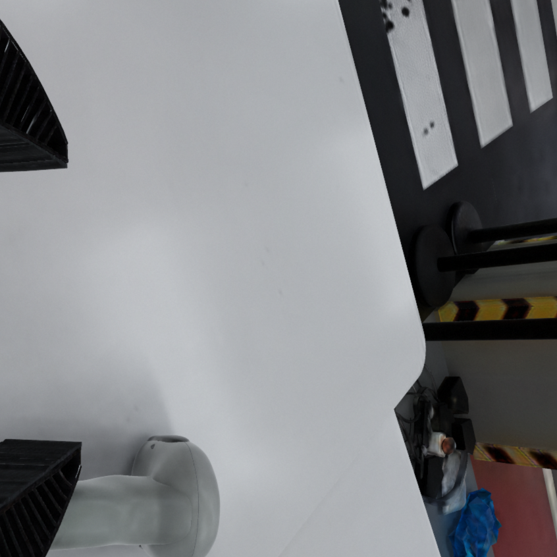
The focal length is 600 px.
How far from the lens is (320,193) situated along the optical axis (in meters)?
0.541

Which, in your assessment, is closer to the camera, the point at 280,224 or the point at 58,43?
the point at 58,43

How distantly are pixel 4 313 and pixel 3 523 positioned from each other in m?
0.191

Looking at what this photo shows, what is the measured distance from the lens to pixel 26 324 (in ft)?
1.032

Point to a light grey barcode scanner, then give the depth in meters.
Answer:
(112, 513), 0.272 meters

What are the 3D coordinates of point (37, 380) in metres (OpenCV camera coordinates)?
(-0.130, 0.055, 0.317)

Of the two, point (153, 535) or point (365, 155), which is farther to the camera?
point (365, 155)

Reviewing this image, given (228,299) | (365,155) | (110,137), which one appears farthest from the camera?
(365,155)

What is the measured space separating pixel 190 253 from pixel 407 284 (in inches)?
12.59

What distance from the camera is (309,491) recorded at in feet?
1.625

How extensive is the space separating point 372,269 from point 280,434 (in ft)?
0.680

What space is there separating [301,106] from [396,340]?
0.259 meters

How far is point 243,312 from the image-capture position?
0.449 metres

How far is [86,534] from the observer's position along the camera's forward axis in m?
0.266

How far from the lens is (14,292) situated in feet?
1.020

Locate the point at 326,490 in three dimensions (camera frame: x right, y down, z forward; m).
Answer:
(0.042, 0.183, 0.514)

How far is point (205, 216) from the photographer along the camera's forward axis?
425mm

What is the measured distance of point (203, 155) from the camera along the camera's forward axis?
42.9 cm
